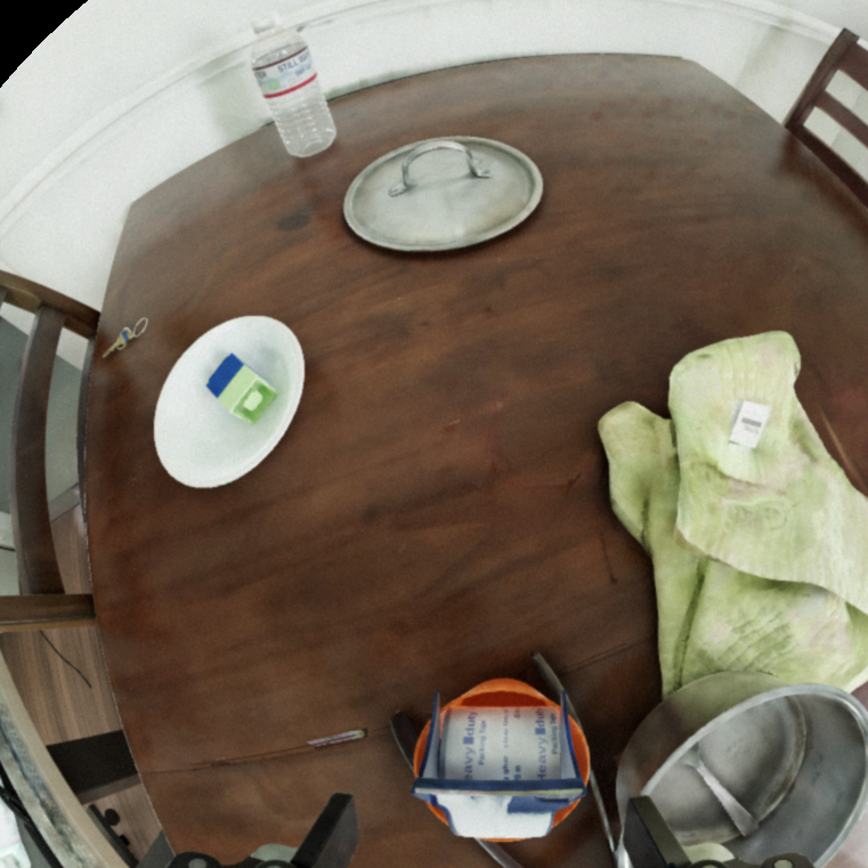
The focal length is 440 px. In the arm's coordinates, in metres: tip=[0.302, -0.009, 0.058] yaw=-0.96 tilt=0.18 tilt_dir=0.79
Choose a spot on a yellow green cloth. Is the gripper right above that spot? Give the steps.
Yellow green cloth: pixel (785, 518)
Where the gripper would land: (492, 793)
Error right in the image ≈ 0.163 m
Error up in the image ≈ 0.108 m
Image right, in the arm's axes = (cos(yaw), sin(yaw)) = (cos(-0.96), sin(-0.96)) = (0.574, -0.819)
Image up, in the arm's axes = (-sin(yaw), cos(yaw)) = (0.819, 0.574)
Move = error right × image right + error up × image up = 0.163 × (0.574, -0.819) + 0.108 × (0.819, 0.574) = (0.182, -0.072) m
Target = tip + move = (0.302, -0.009) + (0.182, -0.072) = (0.484, -0.081) m
Length of the move = √(0.182² + (-0.072)²) = 0.196 m
Lined up (within 0.02 m)? 0.196 ≥ 0.02, so no
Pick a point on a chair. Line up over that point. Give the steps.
Chair: pixel (38, 546)
Where the gripper would land: (492, 793)
Error right in the image ≈ -0.425 m
Error up in the image ≈ 0.085 m
Image right, in the arm's axes = (cos(yaw), sin(yaw)) = (cos(-0.96), sin(-0.96)) = (0.574, -0.819)
Image up, in the arm's axes = (-sin(yaw), cos(yaw)) = (0.819, 0.574)
Move = error right × image right + error up × image up = -0.425 × (0.574, -0.819) + 0.085 × (0.819, 0.574) = (-0.174, 0.397) m
Target = tip + move = (0.302, -0.009) + (-0.174, 0.397) = (0.128, 0.388) m
Length of the move = √((-0.174)² + 0.397²) = 0.433 m
Lined up already (within 0.02 m)? 0.433 ≥ 0.02, so no
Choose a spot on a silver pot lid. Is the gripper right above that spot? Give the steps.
Silver pot lid: pixel (403, 207)
Where the gripper would land: (492, 793)
Error right in the image ≈ -0.085 m
Error up in the image ≈ 0.406 m
Image right, in the arm's axes = (cos(yaw), sin(yaw)) = (cos(-0.96), sin(-0.96)) = (0.574, -0.819)
Image up, in the arm's axes = (-sin(yaw), cos(yaw)) = (0.819, 0.574)
Move = error right × image right + error up × image up = -0.085 × (0.574, -0.819) + 0.406 × (0.819, 0.574) = (0.284, 0.303) m
Target = tip + move = (0.302, -0.009) + (0.284, 0.303) = (0.586, 0.294) m
Length of the move = √(0.284² + 0.303²) = 0.415 m
Lined up (within 0.02 m)? 0.415 ≥ 0.02, so no
